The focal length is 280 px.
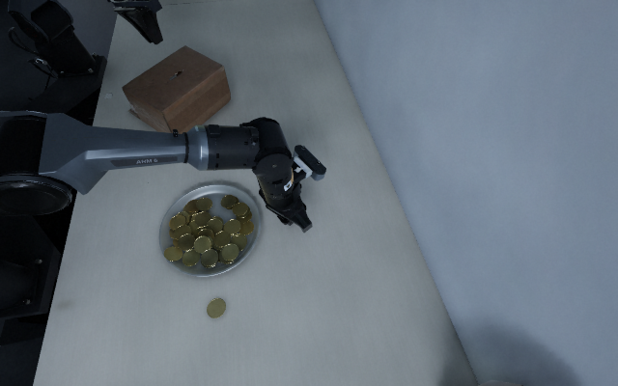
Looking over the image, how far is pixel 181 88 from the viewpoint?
24.79 inches

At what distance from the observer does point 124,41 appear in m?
0.873

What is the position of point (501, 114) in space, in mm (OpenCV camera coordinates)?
(227, -93, 328)

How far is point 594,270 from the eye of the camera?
0.853 feet

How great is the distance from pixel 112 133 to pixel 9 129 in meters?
0.088

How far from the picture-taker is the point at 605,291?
25.4cm

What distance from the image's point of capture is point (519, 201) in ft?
1.070

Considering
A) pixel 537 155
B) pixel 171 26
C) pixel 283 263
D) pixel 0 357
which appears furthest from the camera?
pixel 0 357

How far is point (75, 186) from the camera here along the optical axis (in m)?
0.283

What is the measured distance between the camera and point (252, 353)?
474mm

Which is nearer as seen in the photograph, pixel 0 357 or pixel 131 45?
pixel 131 45

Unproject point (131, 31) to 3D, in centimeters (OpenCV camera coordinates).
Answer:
(-57.2, -52.2, 89.8)

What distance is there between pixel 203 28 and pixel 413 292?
99.7cm

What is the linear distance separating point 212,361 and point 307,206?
0.334 meters

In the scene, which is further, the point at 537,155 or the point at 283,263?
the point at 283,263

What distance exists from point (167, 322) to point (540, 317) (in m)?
0.554

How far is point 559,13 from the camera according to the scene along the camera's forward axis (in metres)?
0.251
